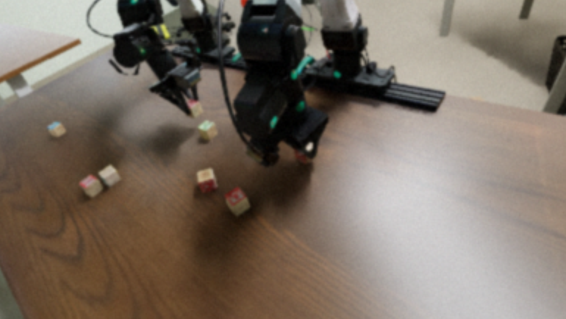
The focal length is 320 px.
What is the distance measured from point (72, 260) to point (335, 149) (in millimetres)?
526

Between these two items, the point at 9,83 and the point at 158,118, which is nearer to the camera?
the point at 158,118

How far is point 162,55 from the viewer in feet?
2.191

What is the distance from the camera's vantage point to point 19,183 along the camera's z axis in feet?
2.330

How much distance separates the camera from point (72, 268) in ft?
1.734

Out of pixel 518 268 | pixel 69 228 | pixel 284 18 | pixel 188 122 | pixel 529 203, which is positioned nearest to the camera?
pixel 284 18

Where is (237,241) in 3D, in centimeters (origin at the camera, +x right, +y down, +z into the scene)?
(-8.1, 13.0, 53.5)

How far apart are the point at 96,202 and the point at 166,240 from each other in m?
0.212

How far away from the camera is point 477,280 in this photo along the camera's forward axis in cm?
46.4

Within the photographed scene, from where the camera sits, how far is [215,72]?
3.219 feet

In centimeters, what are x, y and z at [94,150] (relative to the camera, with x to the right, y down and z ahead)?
(-48.8, -2.4, 76.6)

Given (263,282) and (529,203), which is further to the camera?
(529,203)

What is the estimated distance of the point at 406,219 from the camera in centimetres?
53.5

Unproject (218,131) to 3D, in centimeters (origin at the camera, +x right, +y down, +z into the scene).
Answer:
(-16.3, -7.0, 75.6)

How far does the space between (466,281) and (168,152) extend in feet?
1.917

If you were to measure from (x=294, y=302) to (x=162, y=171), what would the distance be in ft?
1.276

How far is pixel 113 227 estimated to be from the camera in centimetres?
58.3

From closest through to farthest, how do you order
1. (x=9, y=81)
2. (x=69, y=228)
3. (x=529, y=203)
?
(x=529, y=203)
(x=69, y=228)
(x=9, y=81)

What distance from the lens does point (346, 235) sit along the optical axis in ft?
1.721

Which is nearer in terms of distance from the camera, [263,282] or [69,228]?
[263,282]

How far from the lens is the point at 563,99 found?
164.5 centimetres

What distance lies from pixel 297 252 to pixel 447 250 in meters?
0.202

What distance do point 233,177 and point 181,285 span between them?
0.223m
